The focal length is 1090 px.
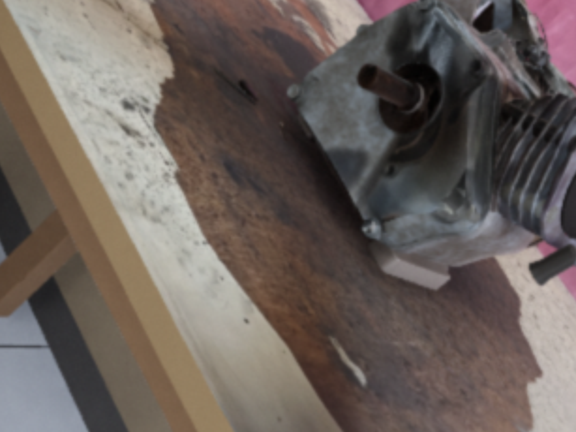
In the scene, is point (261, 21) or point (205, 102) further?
point (261, 21)

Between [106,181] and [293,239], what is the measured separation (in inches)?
6.86

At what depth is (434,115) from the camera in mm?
802

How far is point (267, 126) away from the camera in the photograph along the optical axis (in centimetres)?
85.7

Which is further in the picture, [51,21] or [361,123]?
[361,123]

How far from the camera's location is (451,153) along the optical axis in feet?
2.574

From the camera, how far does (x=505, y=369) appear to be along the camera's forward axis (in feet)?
2.928

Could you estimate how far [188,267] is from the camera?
0.619m

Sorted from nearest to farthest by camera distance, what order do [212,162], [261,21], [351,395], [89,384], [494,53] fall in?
[351,395] < [212,162] < [494,53] < [261,21] < [89,384]

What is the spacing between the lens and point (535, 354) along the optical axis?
3.208 ft

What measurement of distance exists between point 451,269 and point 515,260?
0.202 m

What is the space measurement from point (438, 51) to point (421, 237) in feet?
0.465

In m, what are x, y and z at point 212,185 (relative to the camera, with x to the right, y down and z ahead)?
(-0.048, -0.020, 0.714)

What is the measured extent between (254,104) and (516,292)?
0.361 m

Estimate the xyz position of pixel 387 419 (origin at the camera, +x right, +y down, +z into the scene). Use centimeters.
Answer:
(6.1, 12.5, 67.5)

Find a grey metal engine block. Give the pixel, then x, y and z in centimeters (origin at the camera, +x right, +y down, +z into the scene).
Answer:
(533, 201), at (17.3, -1.0, 75.5)

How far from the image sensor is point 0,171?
1.737 meters

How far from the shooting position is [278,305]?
0.669 metres

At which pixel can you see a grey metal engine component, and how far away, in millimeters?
(426, 168), 795 millimeters
